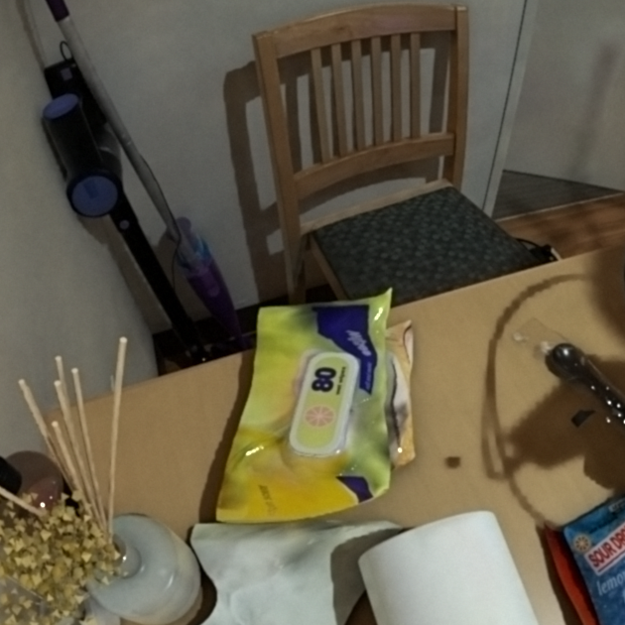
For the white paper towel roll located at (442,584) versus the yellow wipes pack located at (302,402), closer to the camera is the white paper towel roll.
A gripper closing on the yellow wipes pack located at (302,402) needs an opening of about 4.6 inches.
